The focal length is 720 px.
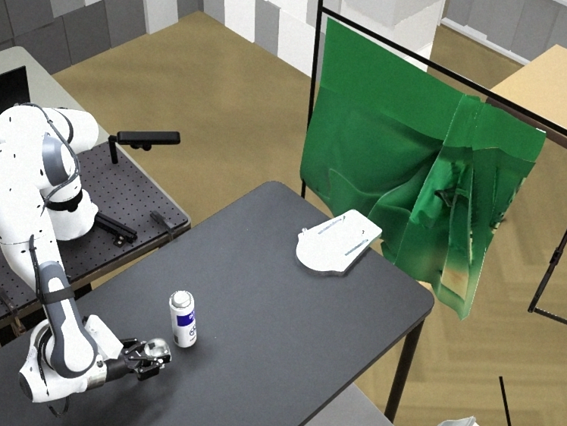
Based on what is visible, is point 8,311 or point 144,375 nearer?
point 144,375

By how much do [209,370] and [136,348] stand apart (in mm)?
203

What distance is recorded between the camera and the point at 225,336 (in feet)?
6.32

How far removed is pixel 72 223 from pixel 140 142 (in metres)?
0.30

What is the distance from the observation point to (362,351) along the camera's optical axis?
1911 millimetres

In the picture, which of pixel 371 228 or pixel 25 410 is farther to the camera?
pixel 371 228

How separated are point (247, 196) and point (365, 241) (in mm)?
409

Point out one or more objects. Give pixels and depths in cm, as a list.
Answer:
- white spray can (185, 301): 178.1 cm
- flat whitish board (326, 244): 214.7 cm

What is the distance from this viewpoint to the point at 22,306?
1942 millimetres

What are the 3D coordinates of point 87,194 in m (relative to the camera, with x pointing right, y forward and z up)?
(-0.561, 2.068, 0.052)

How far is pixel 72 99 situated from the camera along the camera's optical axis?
261.4 centimetres

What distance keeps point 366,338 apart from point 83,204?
2.860 feet

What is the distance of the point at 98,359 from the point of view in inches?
64.96

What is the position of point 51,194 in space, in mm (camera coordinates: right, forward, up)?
(-484, 1507, 38)

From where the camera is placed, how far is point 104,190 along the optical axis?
2269 mm

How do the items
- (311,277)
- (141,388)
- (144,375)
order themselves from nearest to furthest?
1. (144,375)
2. (141,388)
3. (311,277)

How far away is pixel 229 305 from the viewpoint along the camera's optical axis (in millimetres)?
1998

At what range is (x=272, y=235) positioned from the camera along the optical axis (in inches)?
86.25
